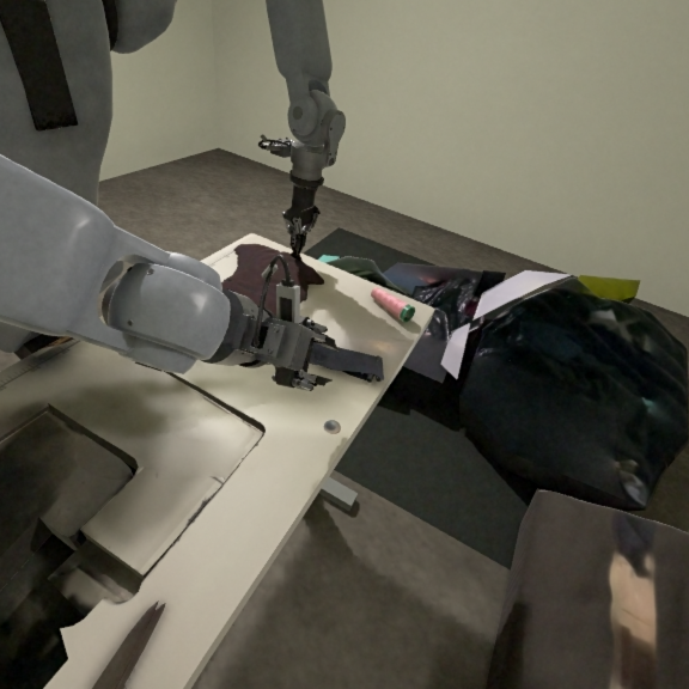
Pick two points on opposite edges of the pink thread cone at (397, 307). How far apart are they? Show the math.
Actual size ≈ 10.7 cm
Edges: (371, 292), (412, 316)
Apparent size = √((412 - 371)² + (316 - 292)²) = 48 px
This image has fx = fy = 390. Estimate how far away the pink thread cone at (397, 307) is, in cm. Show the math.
Distance = focal length × actual size / apparent size = 390 × 10.7 / 48 = 86.9 cm
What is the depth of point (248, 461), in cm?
54.8
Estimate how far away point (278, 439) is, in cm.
58.1
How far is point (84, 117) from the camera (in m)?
0.582
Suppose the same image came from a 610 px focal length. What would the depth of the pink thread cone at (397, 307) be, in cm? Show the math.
Distance = focal length × actual size / apparent size = 610 × 10.7 / 48 = 136.0 cm
